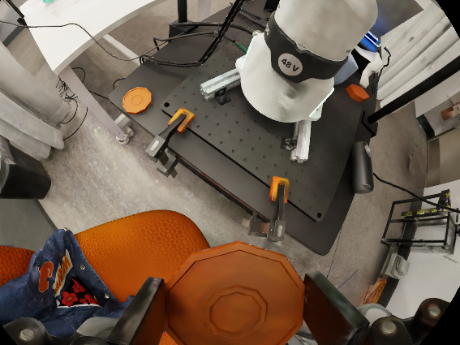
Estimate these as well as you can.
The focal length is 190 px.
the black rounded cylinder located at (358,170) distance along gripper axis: 24.8 centimeters
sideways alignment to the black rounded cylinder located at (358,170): 28.9 centimeters to the right
